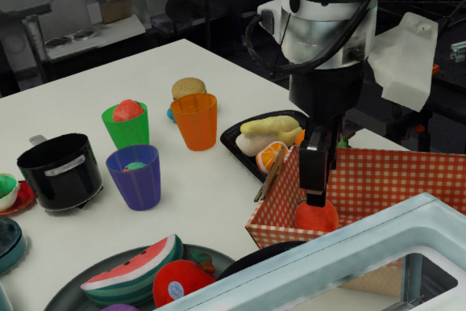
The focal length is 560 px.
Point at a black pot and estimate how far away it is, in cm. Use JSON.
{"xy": [57, 177], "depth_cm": 81.4}
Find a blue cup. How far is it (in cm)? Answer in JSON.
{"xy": [145, 193], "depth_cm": 81.2}
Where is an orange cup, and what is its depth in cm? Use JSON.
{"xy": [195, 134], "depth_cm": 93.1}
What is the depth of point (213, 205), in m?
0.82
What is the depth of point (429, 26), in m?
0.54
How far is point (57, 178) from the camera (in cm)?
81.6
